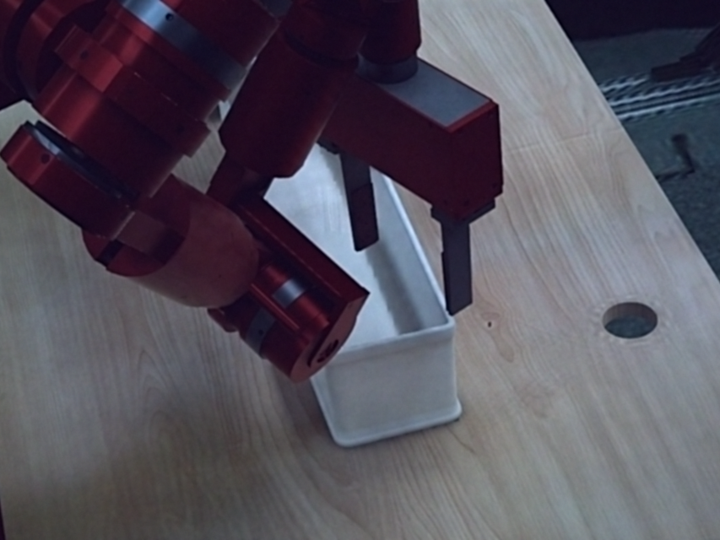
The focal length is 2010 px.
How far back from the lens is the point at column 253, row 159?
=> 1.29 m.
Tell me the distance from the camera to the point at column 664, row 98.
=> 2.92 m.
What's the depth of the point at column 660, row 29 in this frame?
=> 3.09 m.
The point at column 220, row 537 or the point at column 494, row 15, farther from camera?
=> The point at column 494, row 15.
